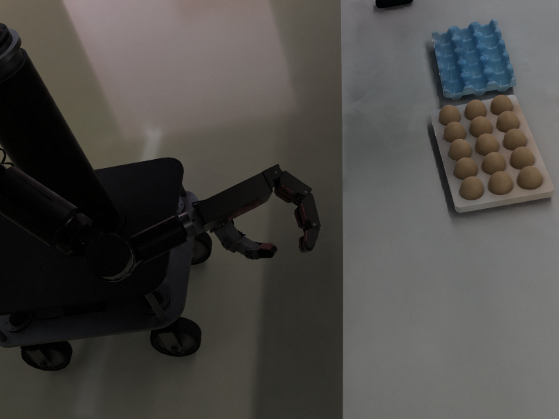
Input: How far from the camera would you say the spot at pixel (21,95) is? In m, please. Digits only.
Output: 1.64
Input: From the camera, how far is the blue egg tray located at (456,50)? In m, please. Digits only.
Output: 1.60
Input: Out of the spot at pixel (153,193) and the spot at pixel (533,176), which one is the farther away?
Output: spot at pixel (153,193)
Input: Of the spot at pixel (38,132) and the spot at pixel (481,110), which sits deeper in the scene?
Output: spot at pixel (38,132)
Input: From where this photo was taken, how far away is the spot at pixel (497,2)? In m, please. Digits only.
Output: 1.75
